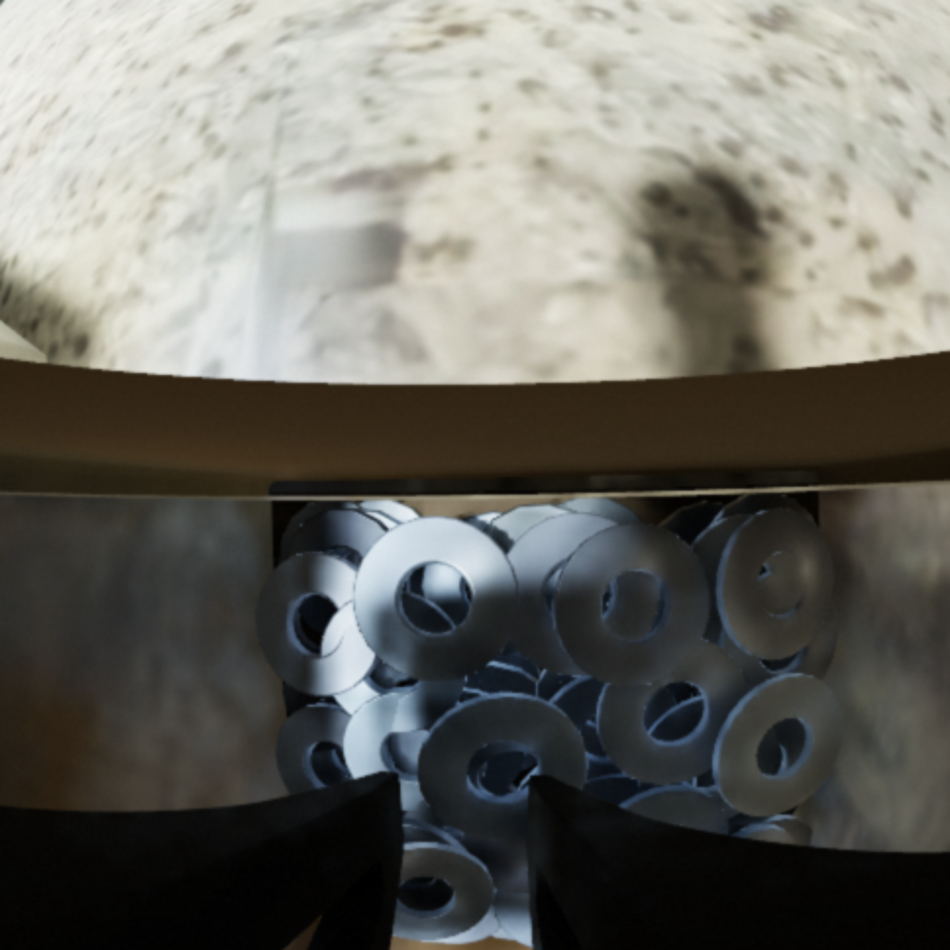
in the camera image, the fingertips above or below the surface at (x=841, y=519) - below
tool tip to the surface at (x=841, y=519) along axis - 0.2 inches
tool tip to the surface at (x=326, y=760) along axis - 0.8 inches
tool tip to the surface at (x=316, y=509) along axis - 0.9 inches
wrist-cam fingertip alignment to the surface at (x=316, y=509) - left by 1.1 inches, up by 1.7 inches
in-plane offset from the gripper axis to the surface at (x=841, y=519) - right by 2.5 inches, up by 1.6 inches
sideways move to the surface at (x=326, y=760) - left by 1.1 inches
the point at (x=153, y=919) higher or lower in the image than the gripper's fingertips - lower
